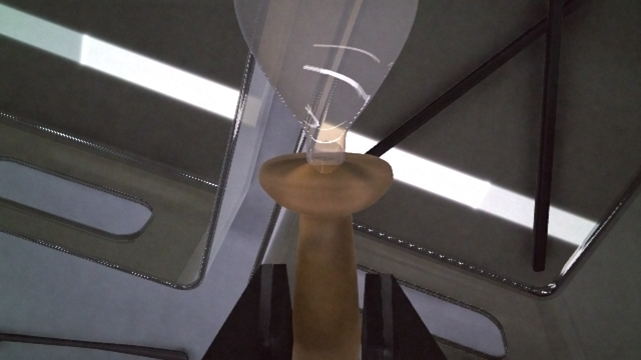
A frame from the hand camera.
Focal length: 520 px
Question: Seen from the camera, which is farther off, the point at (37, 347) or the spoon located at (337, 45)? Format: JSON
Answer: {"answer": "point at (37, 347)"}

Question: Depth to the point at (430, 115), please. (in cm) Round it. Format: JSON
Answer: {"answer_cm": 23}

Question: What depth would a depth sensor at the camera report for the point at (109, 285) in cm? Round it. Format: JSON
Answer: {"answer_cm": 32}

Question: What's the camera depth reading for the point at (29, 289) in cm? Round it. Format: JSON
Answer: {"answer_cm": 34}

